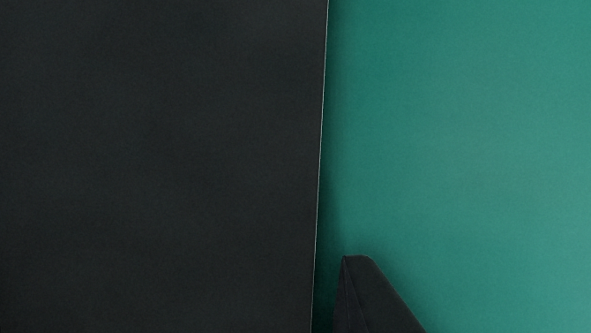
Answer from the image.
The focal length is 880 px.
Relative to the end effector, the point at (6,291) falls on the left.
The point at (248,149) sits 2 cm from the gripper's fingertips.
